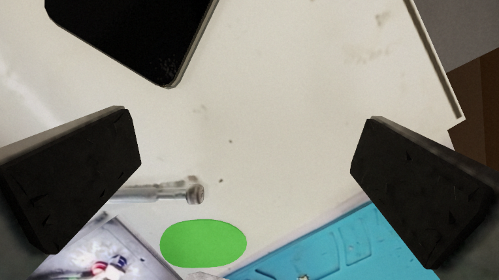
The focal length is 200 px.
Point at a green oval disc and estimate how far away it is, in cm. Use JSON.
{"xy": [194, 239], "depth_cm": 16.7}
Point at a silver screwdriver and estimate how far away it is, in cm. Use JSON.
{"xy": [194, 194], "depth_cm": 14.2}
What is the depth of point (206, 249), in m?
0.170
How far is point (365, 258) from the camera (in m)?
0.171
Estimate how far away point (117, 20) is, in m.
0.107
